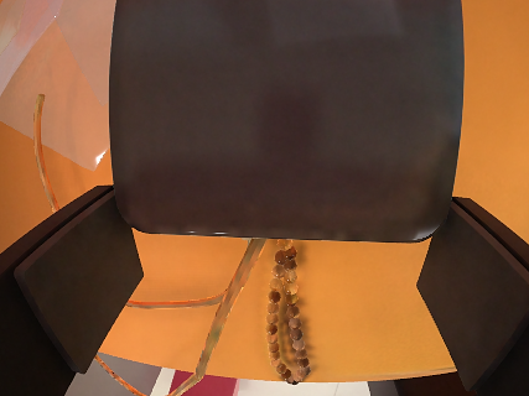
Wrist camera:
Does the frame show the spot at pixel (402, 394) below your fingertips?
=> Yes.
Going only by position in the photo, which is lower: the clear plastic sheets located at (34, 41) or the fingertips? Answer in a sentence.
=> The fingertips are lower in the photo.
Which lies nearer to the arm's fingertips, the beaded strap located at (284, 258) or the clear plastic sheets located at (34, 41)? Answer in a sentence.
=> The beaded strap is the closer one.
